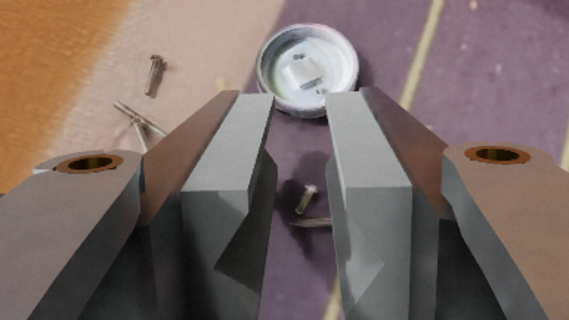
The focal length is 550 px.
### What's the distance to the round grey cap @ [309, 62] from the camera position, in mm? Use a full sentence.
In camera coordinates, the round grey cap @ [309, 62] has a depth of 148 mm.

### Find the real distance, not the image one, between the round grey cap @ [309, 62] and the surface at [491, 230]. In mm, please. Use a full sentence.
The Euclidean distance from the round grey cap @ [309, 62] to the surface at [491, 230] measures 117 mm.

### Out of the surface at [235, 139] and the surface at [491, 230], which one is the farther away? Use a full sentence.
Measured from the camera, the farther of the surface at [235, 139] and the surface at [491, 230] is the surface at [235, 139].

### The surface at [98, 12] is how far from the camera, in mm? Tell me briefly.
The depth at the surface at [98, 12] is 163 mm.

### hey which is further back, the surface at [6, 186] or the surface at [407, 146]
Use a full sentence.
Given the surface at [6, 186] and the surface at [407, 146], the farther one from the lens is the surface at [6, 186].

